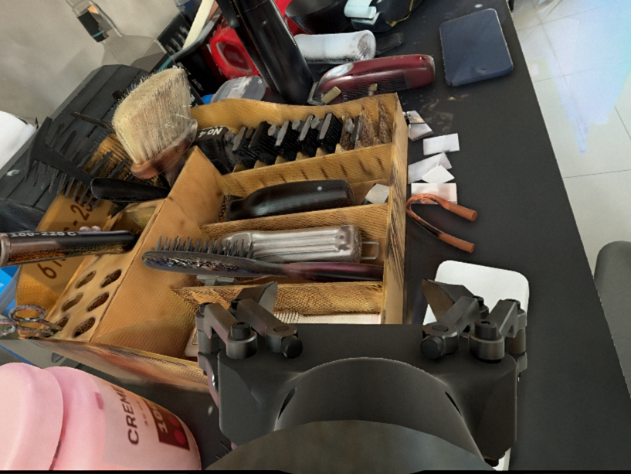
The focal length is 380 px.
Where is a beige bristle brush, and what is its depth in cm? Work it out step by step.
Location: (159, 105)
Opposite edges: (134, 175), (175, 68)
Span in pixels = sqrt((175 - 134)^2 + (175 - 68)^2) = 115 px
Real span: about 12.1 cm
Distance = focal length * real span / span in pixels = 380 * 12.1 / 115 = 40.0 cm
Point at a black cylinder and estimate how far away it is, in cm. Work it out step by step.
Location: (286, 78)
Opposite edges: (264, 63), (298, 46)
Span in pixels = sqrt((298 - 264)^2 + (63 - 46)^2) = 38 px
Real span: about 5.6 cm
Distance = focal length * real span / span in pixels = 380 * 5.6 / 38 = 56.0 cm
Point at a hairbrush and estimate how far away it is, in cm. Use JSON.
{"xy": [329, 272], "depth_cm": 33.5}
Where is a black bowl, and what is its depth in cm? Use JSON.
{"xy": [322, 3], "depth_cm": 77.4}
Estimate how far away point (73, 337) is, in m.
0.318
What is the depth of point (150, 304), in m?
0.361
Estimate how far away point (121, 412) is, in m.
0.265
